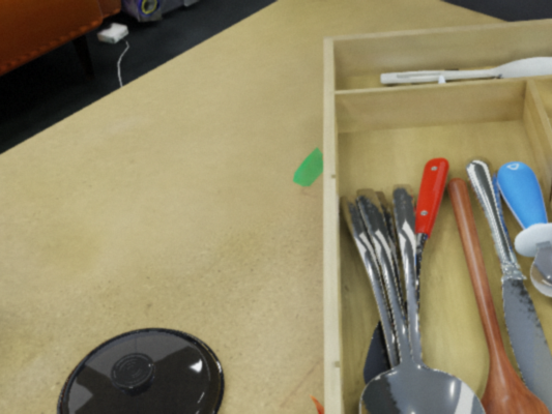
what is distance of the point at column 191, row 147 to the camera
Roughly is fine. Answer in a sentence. From where the picture was taken, the point at column 191, row 147 is about 0.82 m away.
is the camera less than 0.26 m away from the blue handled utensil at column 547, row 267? No
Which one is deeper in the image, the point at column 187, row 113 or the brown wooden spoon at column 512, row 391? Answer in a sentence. Of the brown wooden spoon at column 512, row 391 and the point at column 187, row 113, the more remote from the camera is the point at column 187, row 113.
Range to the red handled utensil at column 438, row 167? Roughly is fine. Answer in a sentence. As far as I can tell, the red handled utensil at column 438, row 167 is 0.55 m from the camera.
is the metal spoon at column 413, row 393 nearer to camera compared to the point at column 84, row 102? Yes
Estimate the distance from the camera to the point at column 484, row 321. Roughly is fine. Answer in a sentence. The range from the camera to the point at column 484, row 321 is 0.44 m.
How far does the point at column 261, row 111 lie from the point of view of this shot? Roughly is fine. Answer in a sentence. Looking through the camera, the point at column 261, row 111 is about 0.86 m away.
